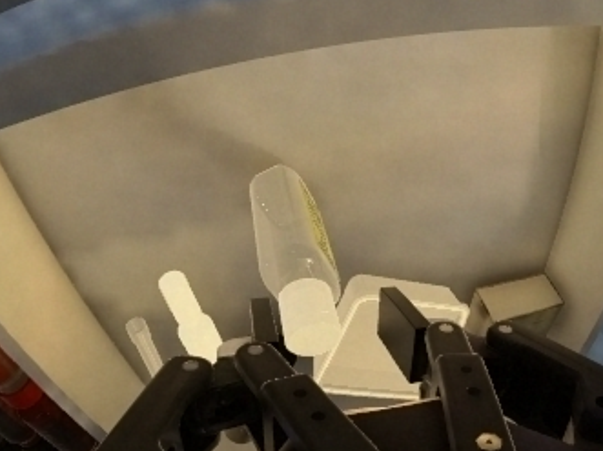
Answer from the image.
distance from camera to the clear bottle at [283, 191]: 20.7 cm.
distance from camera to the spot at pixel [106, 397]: 26.9 cm.
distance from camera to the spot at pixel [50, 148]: 20.3 cm.
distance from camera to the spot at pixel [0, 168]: 20.0 cm.
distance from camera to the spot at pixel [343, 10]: 7.0 cm.
